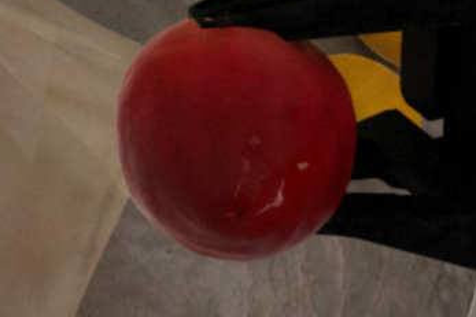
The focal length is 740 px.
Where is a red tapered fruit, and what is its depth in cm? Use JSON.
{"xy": [235, 129], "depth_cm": 13.9}
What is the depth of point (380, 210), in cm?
19.0
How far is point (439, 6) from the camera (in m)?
0.163
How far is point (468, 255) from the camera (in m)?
0.195
